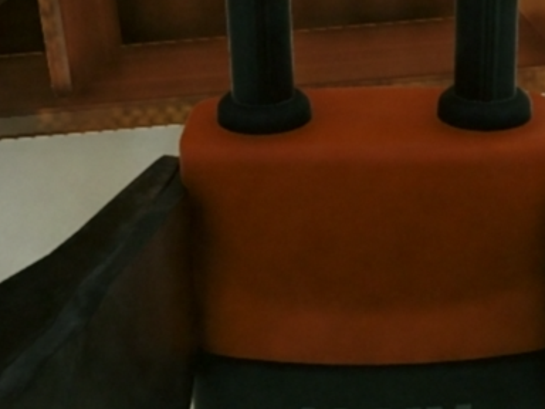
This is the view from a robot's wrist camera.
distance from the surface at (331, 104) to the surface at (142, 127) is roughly 7 centimetres
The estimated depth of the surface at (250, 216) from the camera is 13 centimetres.
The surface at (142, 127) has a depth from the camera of 20 centimetres.
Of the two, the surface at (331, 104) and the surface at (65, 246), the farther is the surface at (331, 104).
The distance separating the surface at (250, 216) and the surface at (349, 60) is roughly 8 centimetres.
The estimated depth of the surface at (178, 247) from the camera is 13 centimetres.
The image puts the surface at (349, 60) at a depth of 21 centimetres.
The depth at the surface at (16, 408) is 8 centimetres.
